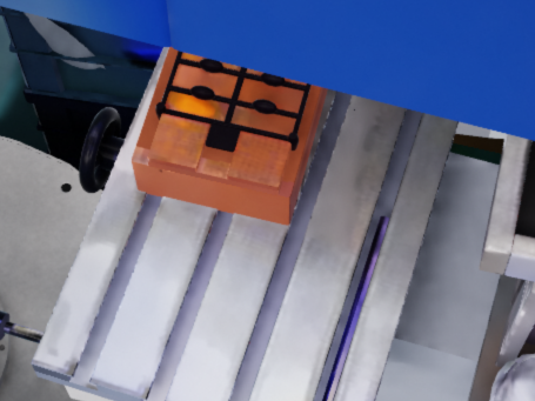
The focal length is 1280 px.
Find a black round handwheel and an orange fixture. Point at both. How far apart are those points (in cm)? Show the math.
Black round handwheel: at (98, 149), depth ≈ 65.8 cm
Orange fixture: at (168, 166), depth ≈ 55.4 cm
Offset in the image plane ≈ 4.6 cm
Depth offset = 65.8 - 55.4 = 10.4 cm
Straight-line distance = sqrt(offset in the image plane^2 + depth offset^2) = sqrt(4.6^2 + 10.4^2) = 11.4 cm
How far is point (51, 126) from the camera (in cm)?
150.8
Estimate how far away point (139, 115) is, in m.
0.601
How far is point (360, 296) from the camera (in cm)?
56.8
